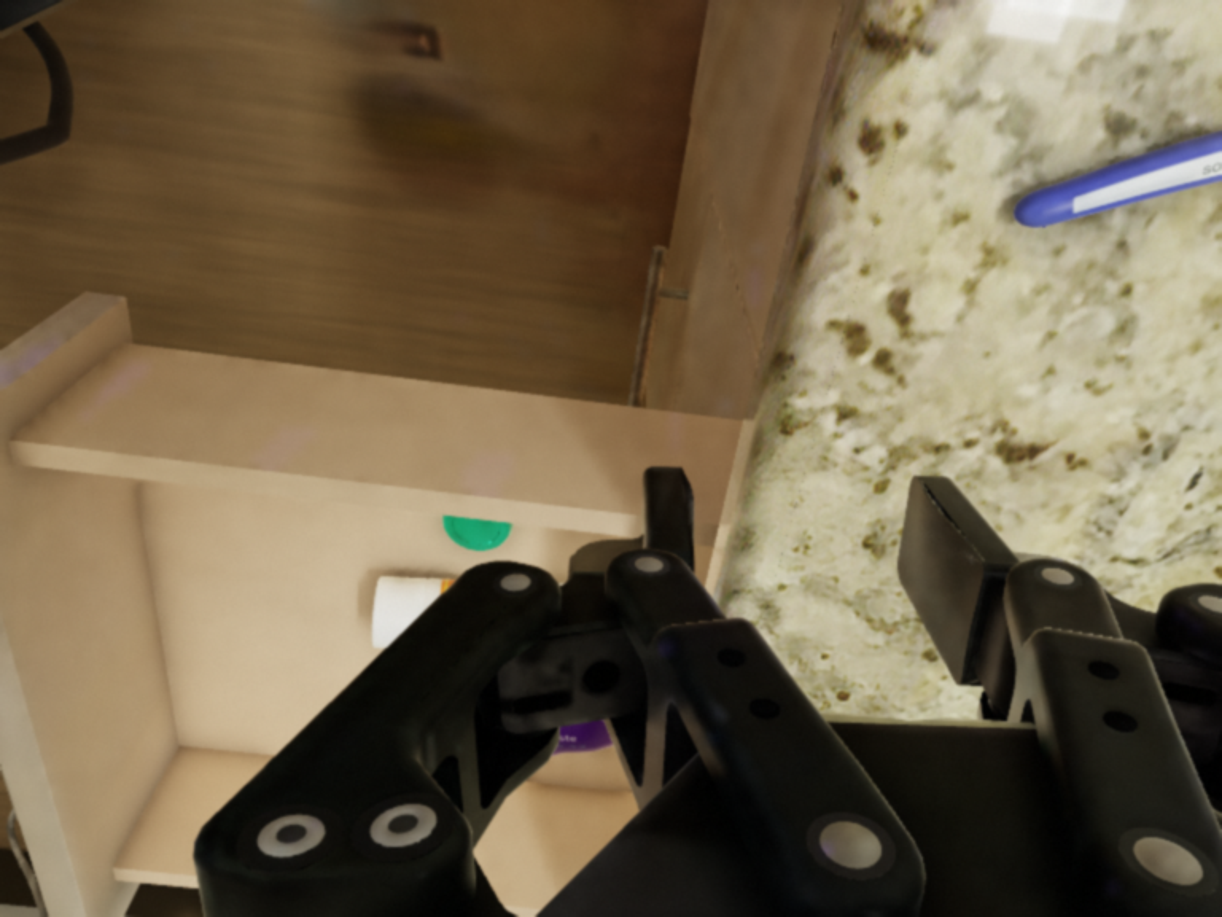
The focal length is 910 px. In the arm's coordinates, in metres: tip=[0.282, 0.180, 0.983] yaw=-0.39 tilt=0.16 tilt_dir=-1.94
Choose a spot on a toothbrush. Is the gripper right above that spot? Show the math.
Toothbrush: at (1132, 174)
Where the gripper would land: (660, 24)
Error right in the image ≈ 0.072 m
Error up in the image ≈ 0.053 m (measured parallel to the ground, though from here the point appears below the landing spot)
Image right, in the arm's axes = (cos(yaw), sin(yaw)) = (cos(-0.39), sin(-0.39)) = (0.925, -0.380)
Image up, in the arm's axes = (-sin(yaw), cos(yaw)) = (0.380, 0.925)
Move = error right * image right + error up * image up = 0.072 * (0.925, -0.380) + 0.053 * (0.380, 0.925) = (0.087, 0.022) m
New position = tip + move = (0.282, 0.180) + (0.087, 0.022) = (0.369, 0.202) m
Length of the move = sqrt(0.087^2 + 0.022^2) = 0.090 m
Lined up (within 0.02 m)? 0.090 >= 0.02, so no
